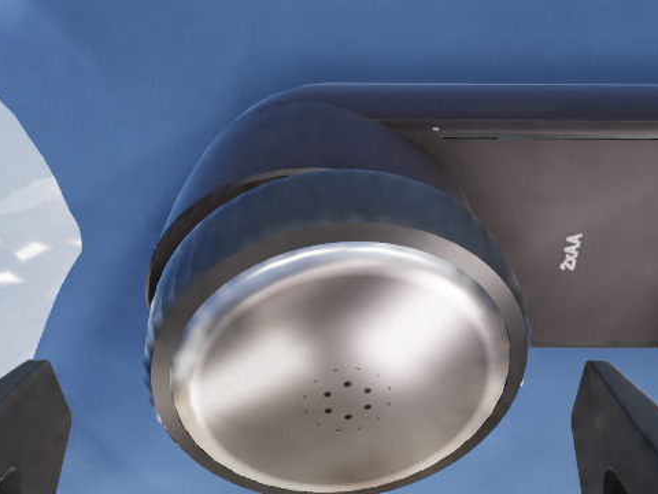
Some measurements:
Depth to the spot at pixel 200,243, please. Measure in m.
0.092
Estimate the distance between the camera and the spot at pixel 40,464. Measure in m.
0.099
Between the spot at pixel 247,146 and the spot at pixel 283,260, what's closest to the camera?
spot at pixel 283,260
please estimate depth for the spot at pixel 277,126
Measure in m.
0.109
